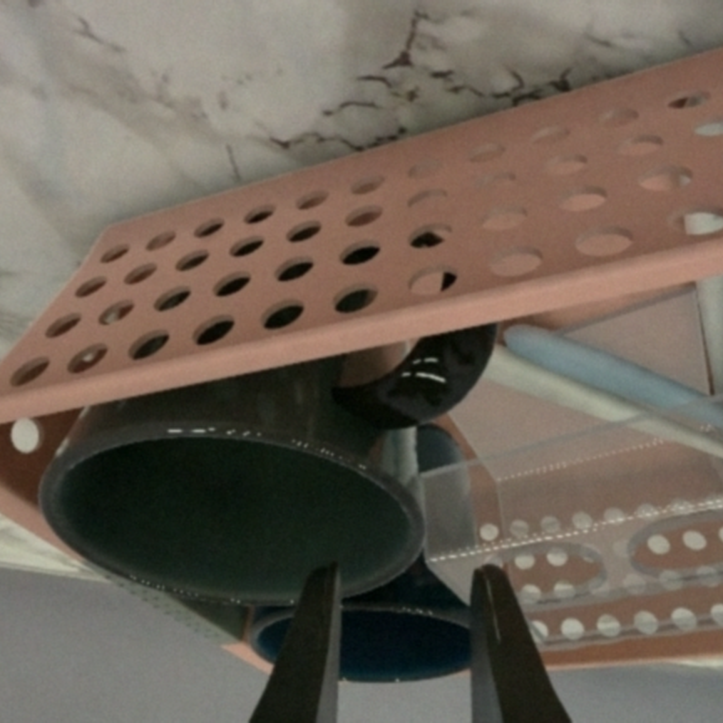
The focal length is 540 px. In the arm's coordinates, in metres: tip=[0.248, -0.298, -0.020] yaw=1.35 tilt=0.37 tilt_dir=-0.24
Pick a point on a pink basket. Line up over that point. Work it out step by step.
Pink basket: pixel (569, 206)
Spot straight below the gripper: (402, 445)
Gap right in the picture ~ 0.051 m
Gap up in the picture ~ 0.033 m
Picture right, in the arm's axes = (cos(yaw), sin(yaw)) = (cos(1.35), sin(1.35)) = (0.219, 0.976)
Picture up, in the arm's axes = (-sin(yaw), cos(yaw)) = (-0.976, 0.219)
Move = gap right * picture right + gap up * picture up = 0.051 * (0.219, 0.976) + 0.033 * (-0.976, 0.219) = (-0.021, 0.057) m
Goal = tip + move = (0.248, -0.298) + (-0.021, 0.057) = (0.227, -0.241) m
Length of the move = sqrt((-0.021)**2 + 0.057**2) = 0.061 m
Lined up to begin with (within 0.02 m)? 0.061 >= 0.02, so no
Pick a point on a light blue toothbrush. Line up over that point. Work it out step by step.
Light blue toothbrush: pixel (623, 375)
Spot straight below the gripper: (402, 445)
Gap right in the picture ~ 0.080 m
Gap up in the picture ~ -0.025 m, after correcting for the viewing angle (in raw pixels, the point is above the landing spot)
Picture right, in the arm's axes = (cos(yaw), sin(yaw)) = (cos(1.35), sin(1.35)) = (0.219, 0.976)
Picture up, in the arm's axes = (-sin(yaw), cos(yaw)) = (-0.976, 0.219)
Move = gap right * picture right + gap up * picture up = 0.080 * (0.219, 0.976) + (-0.025) * (-0.976, 0.219) = (0.042, 0.073) m
Goal = tip + move = (0.248, -0.298) + (0.042, 0.073) = (0.290, -0.225) m
Length of the move = sqrt(0.042**2 + 0.073**2) = 0.084 m
Lined up to begin with (within 0.02 m)? 0.084 >= 0.02, so no
